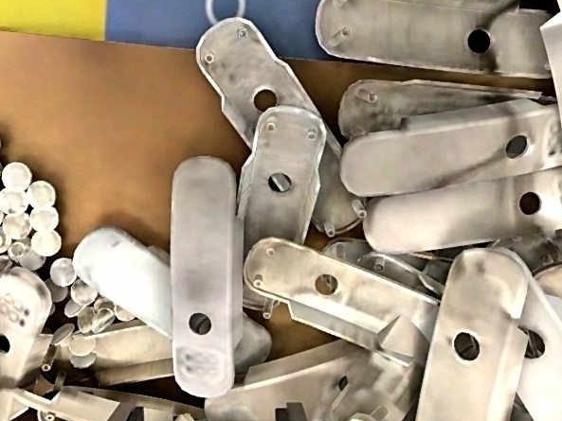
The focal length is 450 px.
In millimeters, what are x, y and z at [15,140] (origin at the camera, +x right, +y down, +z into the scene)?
(-102, -27, 164)

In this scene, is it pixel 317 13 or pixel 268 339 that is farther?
pixel 268 339

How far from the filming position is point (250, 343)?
19.4cm

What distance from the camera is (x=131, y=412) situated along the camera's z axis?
4.48 inches

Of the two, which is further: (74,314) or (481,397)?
(74,314)

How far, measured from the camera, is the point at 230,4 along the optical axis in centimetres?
15.6

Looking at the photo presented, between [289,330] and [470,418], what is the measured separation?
82 millimetres

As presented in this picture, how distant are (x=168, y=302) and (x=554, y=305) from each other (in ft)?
0.439

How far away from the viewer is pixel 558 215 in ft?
0.571

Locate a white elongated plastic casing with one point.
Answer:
(205, 241)

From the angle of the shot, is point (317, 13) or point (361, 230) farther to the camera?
point (361, 230)

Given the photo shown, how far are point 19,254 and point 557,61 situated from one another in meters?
0.209

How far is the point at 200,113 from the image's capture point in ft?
0.543

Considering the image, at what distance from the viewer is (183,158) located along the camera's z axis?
17.2cm

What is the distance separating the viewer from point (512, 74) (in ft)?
0.537

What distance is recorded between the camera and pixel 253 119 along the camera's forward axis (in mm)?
166

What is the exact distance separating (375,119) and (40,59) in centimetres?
12.5

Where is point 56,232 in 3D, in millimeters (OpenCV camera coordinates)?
(-89, 8, 173)
